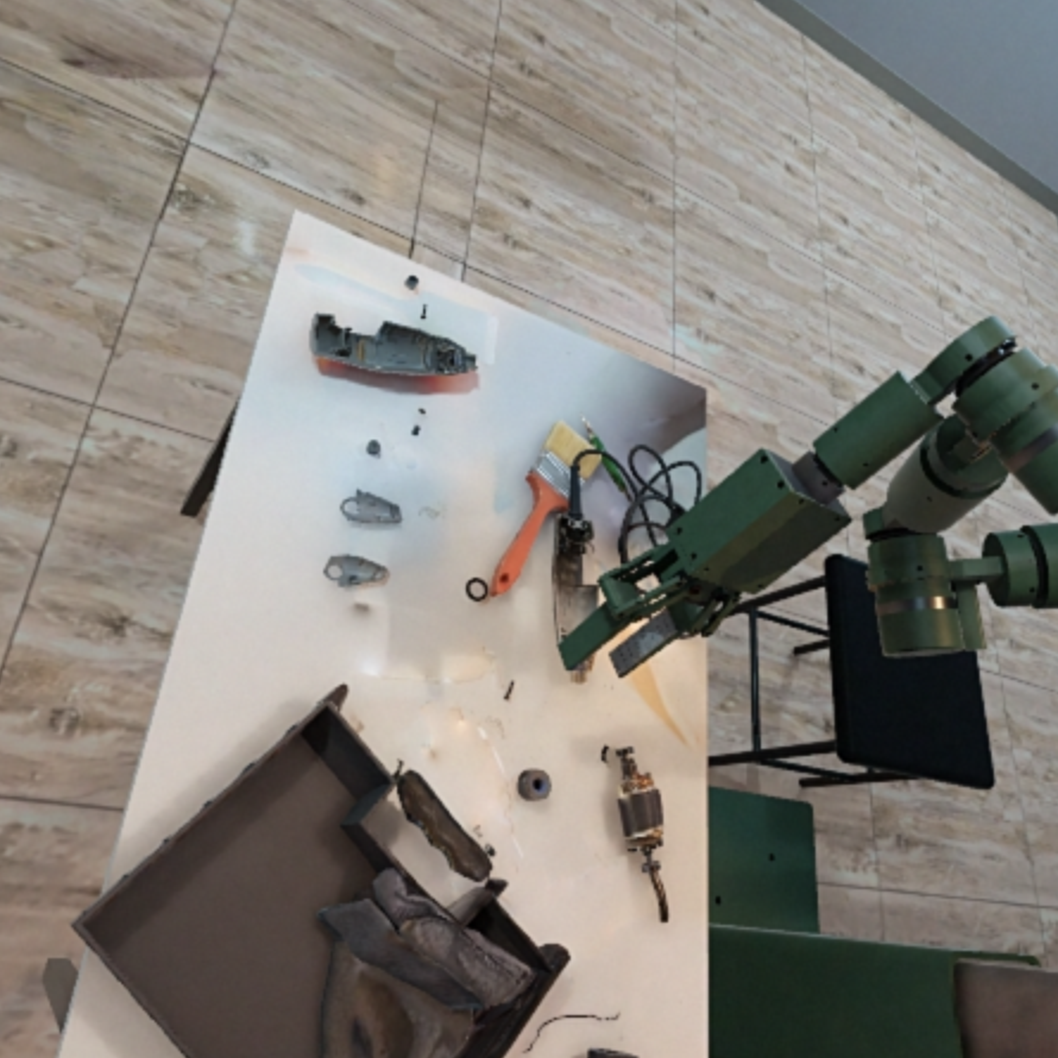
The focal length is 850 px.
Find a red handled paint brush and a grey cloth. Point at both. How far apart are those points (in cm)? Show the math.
Red handled paint brush: at (545, 493), depth ≈ 84.1 cm
Grey cloth: at (479, 966), depth ≈ 60.6 cm
Difference in the image plane ≈ 33.7 cm
Depth difference = 84.1 − 60.6 = 23.5 cm
Straight-line distance = √(difference in the image plane² + depth difference²) = √(33.7² + 23.5²) = 41.1 cm
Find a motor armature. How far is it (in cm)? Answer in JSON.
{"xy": [638, 800], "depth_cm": 75.0}
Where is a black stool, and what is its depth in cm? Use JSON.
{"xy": [892, 726], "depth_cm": 145.3}
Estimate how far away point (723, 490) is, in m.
0.58
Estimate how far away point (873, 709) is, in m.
1.44
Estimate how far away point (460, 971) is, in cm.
60.0
